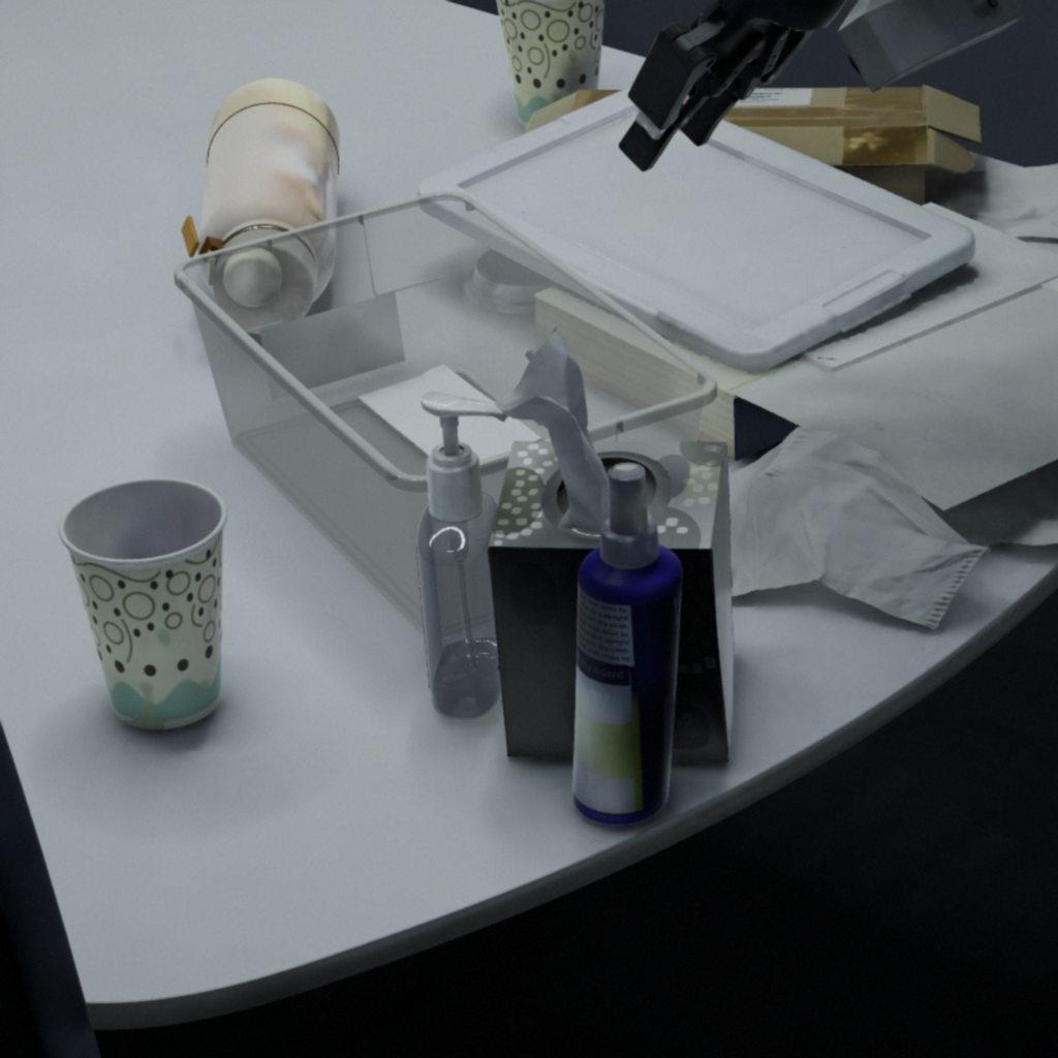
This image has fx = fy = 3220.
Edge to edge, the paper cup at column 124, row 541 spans 7 cm.
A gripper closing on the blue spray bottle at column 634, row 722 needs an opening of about 5 cm.
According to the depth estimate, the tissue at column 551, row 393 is 161 cm from the camera.
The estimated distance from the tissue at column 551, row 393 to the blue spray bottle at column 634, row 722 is 17 cm.
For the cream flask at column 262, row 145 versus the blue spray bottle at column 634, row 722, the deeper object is the cream flask.
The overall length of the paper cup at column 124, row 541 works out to 13 cm.
